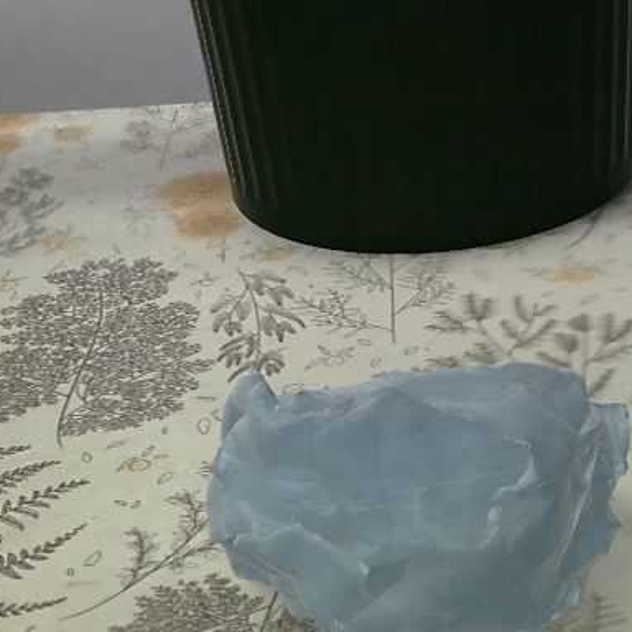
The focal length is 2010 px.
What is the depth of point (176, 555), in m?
0.643
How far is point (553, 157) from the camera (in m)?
0.824
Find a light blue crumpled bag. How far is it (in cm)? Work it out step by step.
Position in the image: (366, 545)
Opposite edges: (205, 497), (610, 497)
Size in pixels = 610 − 205 = 405 px
Actual size ≈ 12.0 cm
Distance = focal length × actual size ÷ size in pixels = 2010 × 12.0 ÷ 405 = 59.6 cm
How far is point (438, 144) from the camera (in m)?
0.806
